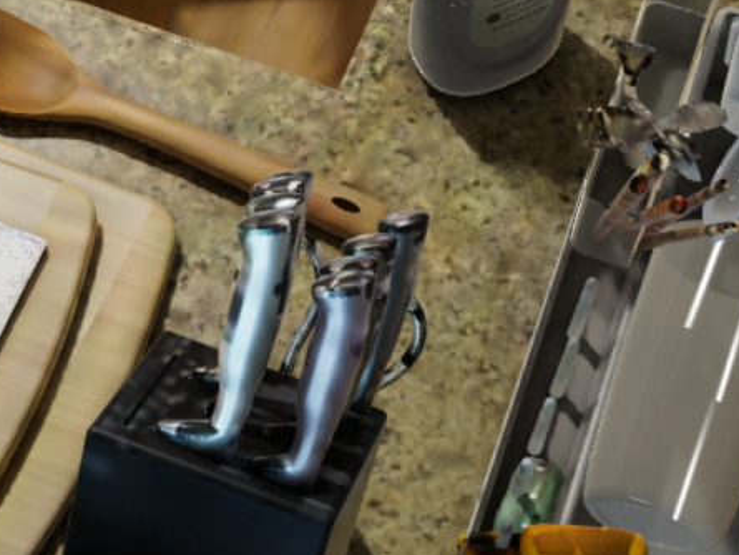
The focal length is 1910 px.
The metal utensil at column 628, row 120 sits 1003 mm from the camera.
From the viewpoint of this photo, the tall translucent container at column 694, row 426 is 1032 mm away.
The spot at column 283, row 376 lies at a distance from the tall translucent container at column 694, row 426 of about 224 mm.
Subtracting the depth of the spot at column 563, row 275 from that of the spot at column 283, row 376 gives -154 mm.
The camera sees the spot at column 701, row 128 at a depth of 1057 mm.
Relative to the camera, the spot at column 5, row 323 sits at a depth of 1145 mm.
